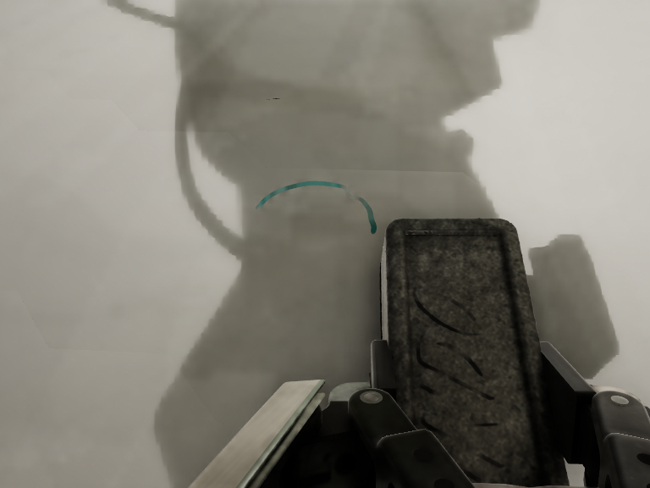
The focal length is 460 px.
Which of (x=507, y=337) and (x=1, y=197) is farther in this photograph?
(x=1, y=197)

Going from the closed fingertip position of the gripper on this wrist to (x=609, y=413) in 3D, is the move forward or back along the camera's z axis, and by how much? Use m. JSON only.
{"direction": "back", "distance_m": 0.057}

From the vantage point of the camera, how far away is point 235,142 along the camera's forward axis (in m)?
0.249

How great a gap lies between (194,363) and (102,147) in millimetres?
138

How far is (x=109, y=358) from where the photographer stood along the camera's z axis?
18.7 cm

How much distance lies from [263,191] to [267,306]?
6.3 cm

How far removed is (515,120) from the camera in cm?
24.5

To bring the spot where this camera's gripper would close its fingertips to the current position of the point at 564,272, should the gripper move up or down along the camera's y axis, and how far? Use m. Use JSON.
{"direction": "up", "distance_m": 0.030}

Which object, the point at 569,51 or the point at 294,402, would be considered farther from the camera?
the point at 569,51

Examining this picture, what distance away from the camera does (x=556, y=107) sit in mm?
249

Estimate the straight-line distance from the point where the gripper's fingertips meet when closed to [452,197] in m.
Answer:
0.086

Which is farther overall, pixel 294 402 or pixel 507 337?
pixel 507 337

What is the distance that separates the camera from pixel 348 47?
288 millimetres

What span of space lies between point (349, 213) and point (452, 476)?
0.485ft

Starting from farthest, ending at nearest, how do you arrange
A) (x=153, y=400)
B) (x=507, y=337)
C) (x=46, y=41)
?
(x=46, y=41)
(x=153, y=400)
(x=507, y=337)

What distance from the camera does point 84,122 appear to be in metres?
0.265

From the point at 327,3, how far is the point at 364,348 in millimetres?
246

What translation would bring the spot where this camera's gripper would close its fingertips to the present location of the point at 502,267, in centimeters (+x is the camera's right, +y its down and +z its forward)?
(1.8, -3.3, 0.2)

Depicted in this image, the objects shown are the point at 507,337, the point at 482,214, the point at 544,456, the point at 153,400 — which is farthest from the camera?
the point at 482,214

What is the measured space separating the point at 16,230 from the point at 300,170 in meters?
0.138

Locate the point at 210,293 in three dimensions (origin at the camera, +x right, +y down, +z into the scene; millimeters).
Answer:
(-49, 21, 200)

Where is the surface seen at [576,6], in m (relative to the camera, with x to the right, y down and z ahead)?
(0.167, -0.157, 0.299)

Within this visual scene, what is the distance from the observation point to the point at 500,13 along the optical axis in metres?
0.299

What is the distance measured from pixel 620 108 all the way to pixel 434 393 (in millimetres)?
203

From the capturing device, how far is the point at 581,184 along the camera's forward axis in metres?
0.219

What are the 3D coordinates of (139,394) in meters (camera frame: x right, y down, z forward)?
(-0.071, 0.057, 0.179)

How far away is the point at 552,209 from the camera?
21.2cm
